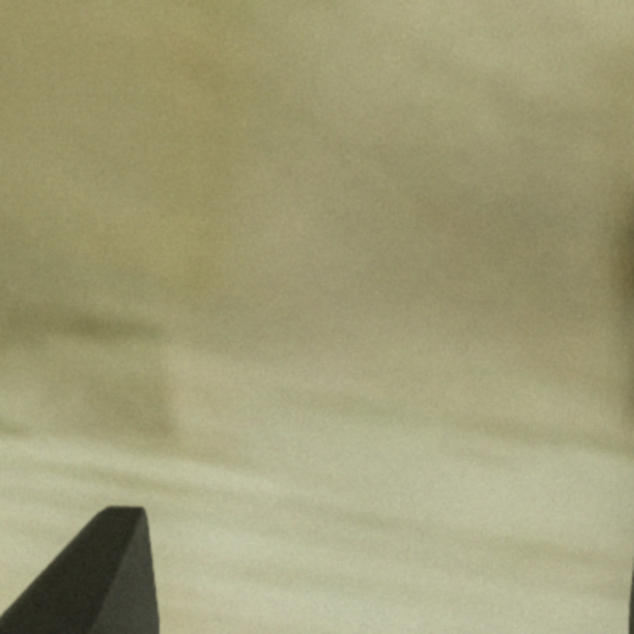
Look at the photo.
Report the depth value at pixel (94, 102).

3.9 inches

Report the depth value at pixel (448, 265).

4.3 inches

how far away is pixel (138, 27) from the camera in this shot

3.7 inches

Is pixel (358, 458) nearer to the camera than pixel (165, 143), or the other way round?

pixel (165, 143)

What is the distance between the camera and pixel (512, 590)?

5.7 inches

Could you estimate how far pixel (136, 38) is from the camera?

3.7 inches

